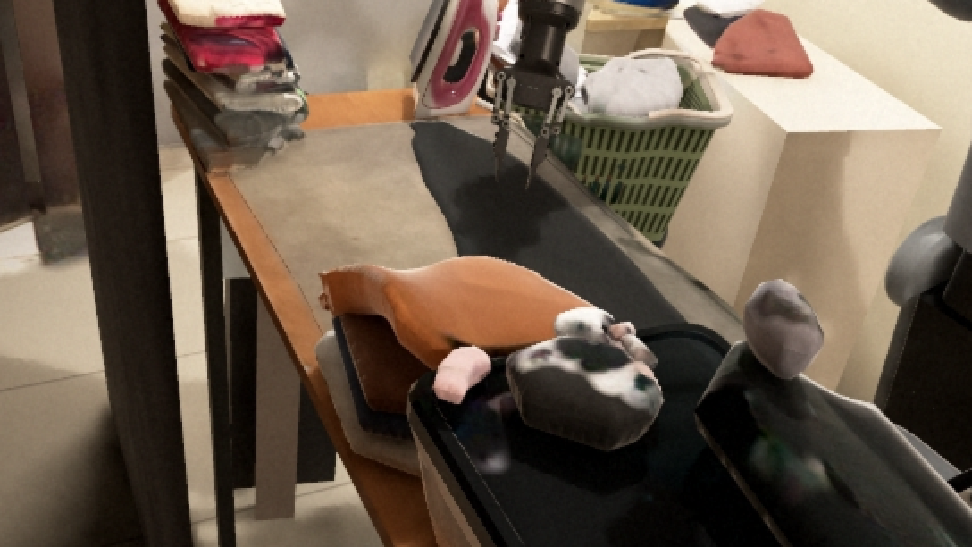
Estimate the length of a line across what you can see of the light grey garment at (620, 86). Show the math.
Physical size ≈ 16.1 cm
Edge pixels: (581, 85), (682, 89)
Size in the image = sqrt((682 - 581)^2 + (89 - 85)^2) = 101 px
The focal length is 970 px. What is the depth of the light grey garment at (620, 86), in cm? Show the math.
Distance = focal length * physical size / size in the image = 970 * 16.1 / 101 = 154.6 cm
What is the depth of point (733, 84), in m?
1.805
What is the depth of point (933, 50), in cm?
193.0
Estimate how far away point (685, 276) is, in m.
1.118
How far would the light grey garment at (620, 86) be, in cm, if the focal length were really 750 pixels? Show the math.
Distance = focal length * physical size / size in the image = 750 * 16.1 / 101 = 119.6 cm
